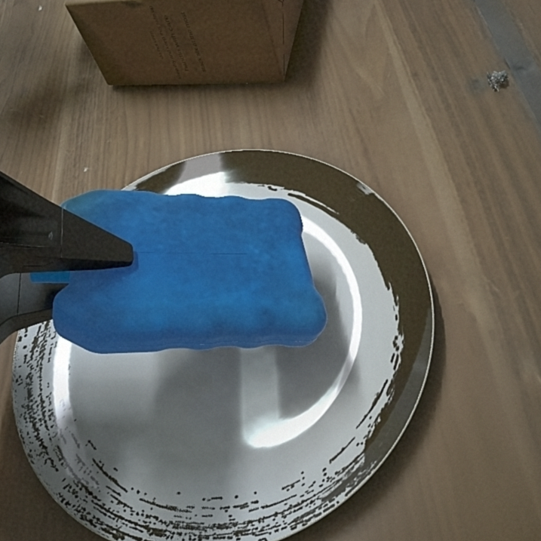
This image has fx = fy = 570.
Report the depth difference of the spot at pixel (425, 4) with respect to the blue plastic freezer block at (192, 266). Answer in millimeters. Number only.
185
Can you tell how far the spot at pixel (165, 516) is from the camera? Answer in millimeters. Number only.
299
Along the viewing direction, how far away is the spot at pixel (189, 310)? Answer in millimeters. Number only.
265
